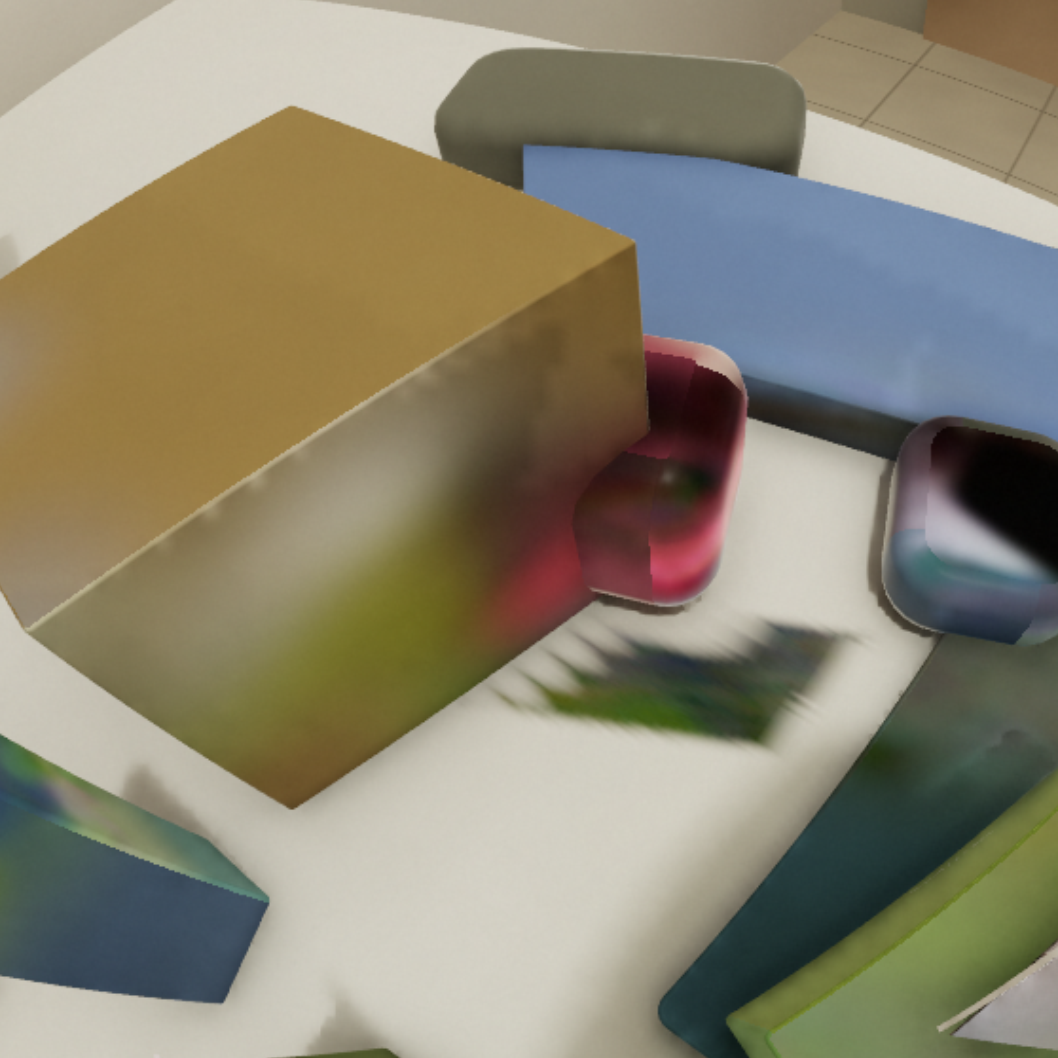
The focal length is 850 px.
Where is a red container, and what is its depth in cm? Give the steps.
Location: (694, 391)
Edges: (632, 599), (696, 343)
Size in pixels = √((696 - 632)² + (599 - 343)²) = 264 px
Physical size ≈ 7.0 cm
Depth = focal length × physical size / size in pixels = 850 × 7.0 / 264 = 22.5 cm
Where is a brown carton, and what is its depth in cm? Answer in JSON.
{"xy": [364, 459], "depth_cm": 14.8}
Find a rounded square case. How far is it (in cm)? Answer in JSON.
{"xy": [964, 560], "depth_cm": 20.4}
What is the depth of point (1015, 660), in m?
0.208
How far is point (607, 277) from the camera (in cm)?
15.5
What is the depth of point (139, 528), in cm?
13.1
